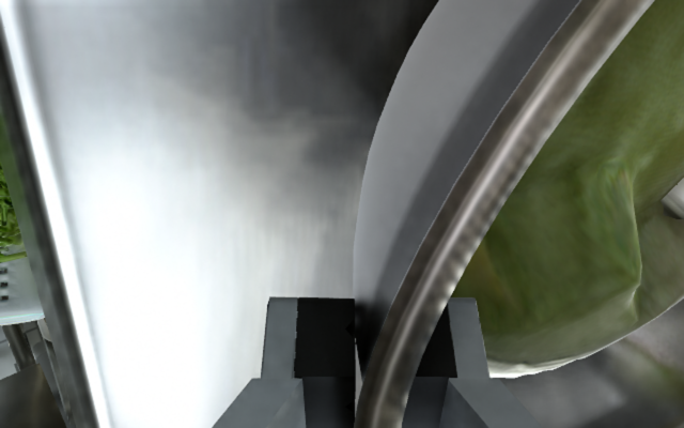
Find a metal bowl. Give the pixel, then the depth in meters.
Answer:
[430, 157], 0.095 meters

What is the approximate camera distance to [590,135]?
0.515ft

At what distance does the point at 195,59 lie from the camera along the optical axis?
0.435 feet

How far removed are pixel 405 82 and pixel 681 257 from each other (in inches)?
4.89

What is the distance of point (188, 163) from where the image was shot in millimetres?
148

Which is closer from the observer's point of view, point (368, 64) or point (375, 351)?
point (375, 351)

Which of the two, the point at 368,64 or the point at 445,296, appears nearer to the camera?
the point at 445,296

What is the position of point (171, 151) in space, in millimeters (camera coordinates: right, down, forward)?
(-35, -13, 143)

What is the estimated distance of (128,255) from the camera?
0.507ft

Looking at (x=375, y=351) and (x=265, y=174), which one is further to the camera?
(x=265, y=174)

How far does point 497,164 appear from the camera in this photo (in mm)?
77

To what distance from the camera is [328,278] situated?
8.07 inches

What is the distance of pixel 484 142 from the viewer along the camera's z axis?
0.252ft

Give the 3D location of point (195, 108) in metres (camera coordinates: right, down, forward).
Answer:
(-0.029, -0.021, 0.140)

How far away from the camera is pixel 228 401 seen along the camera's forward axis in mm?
216

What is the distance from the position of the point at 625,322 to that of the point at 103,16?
142 millimetres

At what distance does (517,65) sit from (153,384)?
14.2cm
